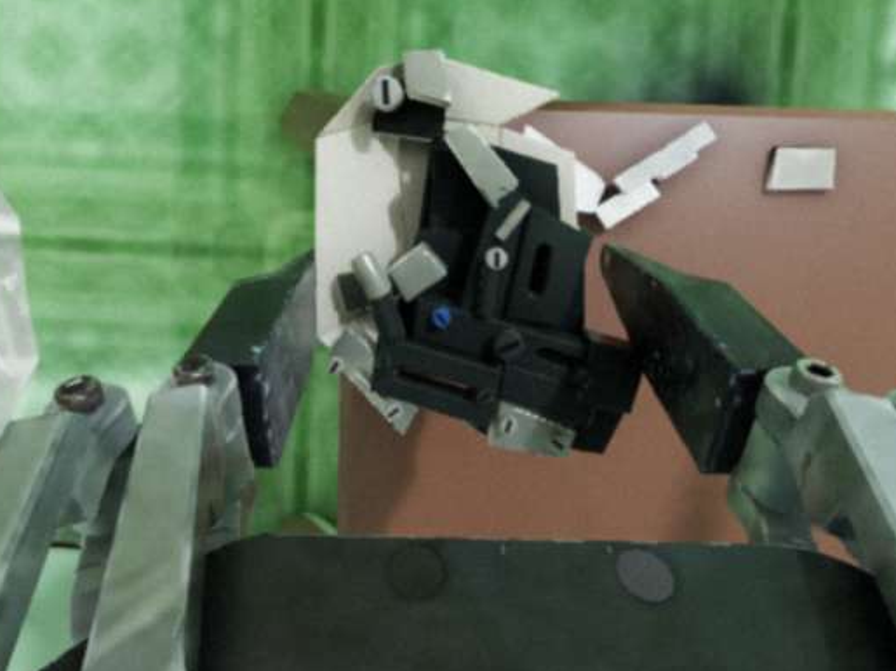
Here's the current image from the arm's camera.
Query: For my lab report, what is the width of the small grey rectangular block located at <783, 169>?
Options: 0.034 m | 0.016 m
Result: 0.016 m
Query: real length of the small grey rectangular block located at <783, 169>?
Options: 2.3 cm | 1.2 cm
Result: 2.3 cm
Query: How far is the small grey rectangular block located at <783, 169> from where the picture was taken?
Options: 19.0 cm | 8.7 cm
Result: 19.0 cm
